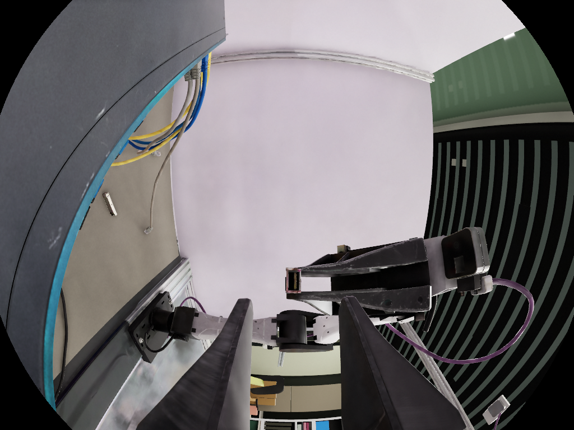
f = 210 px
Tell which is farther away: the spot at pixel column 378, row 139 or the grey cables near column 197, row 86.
spot at pixel column 378, row 139
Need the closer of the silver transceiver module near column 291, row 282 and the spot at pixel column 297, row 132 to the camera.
silver transceiver module near column 291, row 282
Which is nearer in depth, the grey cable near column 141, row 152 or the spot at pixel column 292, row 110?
grey cable near column 141, row 152
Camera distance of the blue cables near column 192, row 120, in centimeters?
26.5
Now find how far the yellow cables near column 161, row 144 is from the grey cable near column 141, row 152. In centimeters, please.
6.9
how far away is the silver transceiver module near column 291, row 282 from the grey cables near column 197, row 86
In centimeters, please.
23.2
